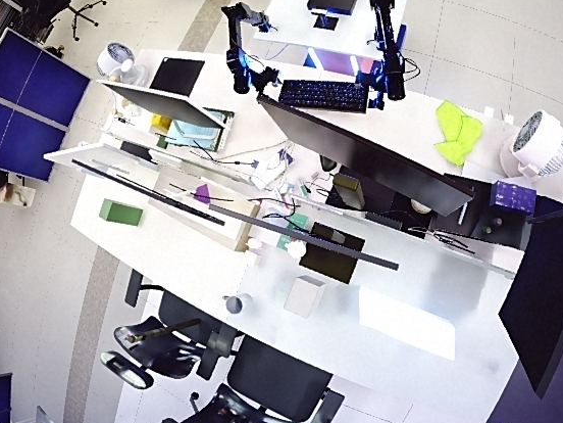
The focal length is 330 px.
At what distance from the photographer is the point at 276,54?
227.6 cm

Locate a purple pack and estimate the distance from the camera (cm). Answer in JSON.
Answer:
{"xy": [506, 193], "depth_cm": 88.0}

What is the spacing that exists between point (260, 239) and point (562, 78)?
242.0 centimetres

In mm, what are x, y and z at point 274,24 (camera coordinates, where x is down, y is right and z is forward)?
(-952, -31, 1470)

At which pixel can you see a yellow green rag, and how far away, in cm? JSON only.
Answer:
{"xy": [458, 137], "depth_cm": 112.8}

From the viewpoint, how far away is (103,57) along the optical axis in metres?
1.370

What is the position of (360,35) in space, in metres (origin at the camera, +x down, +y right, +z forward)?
(-0.812, 0.371, 1.328)

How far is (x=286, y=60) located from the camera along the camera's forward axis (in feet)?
7.392

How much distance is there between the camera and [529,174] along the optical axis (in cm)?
87.4

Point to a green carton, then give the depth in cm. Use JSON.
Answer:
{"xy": [111, 206], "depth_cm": 131.2}

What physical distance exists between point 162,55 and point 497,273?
1980 millimetres

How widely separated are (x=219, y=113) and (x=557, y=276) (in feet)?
4.441

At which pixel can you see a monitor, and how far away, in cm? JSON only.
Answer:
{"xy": [363, 172], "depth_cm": 94.2}

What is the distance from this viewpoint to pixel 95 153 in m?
1.235

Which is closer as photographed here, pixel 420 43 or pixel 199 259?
pixel 199 259

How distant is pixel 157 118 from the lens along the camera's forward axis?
1.412 metres

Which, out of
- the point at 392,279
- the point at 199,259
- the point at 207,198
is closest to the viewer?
the point at 392,279

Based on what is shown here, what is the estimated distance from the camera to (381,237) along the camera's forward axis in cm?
118.1

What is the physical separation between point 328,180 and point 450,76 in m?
1.391

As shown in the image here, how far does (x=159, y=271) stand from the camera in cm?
144.2

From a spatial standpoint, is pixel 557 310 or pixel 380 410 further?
pixel 380 410

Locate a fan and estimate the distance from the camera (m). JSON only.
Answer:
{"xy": [550, 151], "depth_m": 0.778}
